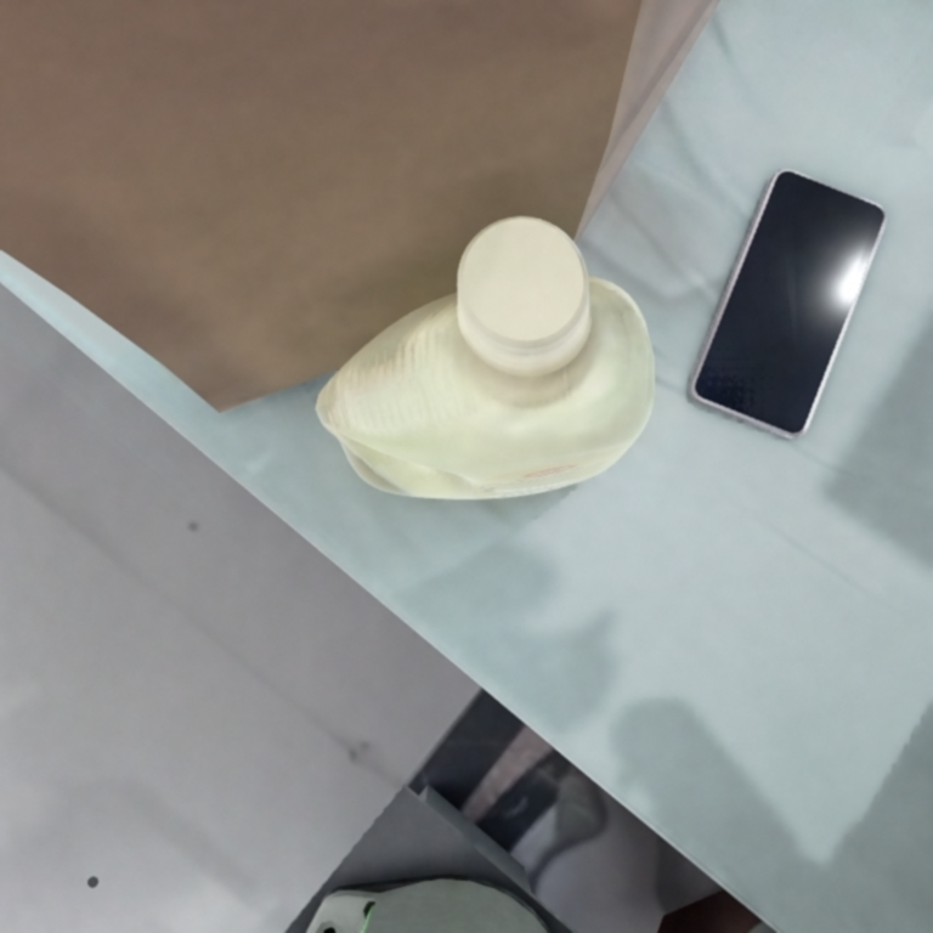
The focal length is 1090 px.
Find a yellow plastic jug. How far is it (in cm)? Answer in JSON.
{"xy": [539, 435], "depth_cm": 48.7}
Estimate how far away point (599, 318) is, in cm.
48.2
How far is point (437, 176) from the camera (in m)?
0.43
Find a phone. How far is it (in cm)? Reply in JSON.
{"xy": [772, 294], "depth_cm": 69.9}
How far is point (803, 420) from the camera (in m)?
0.69
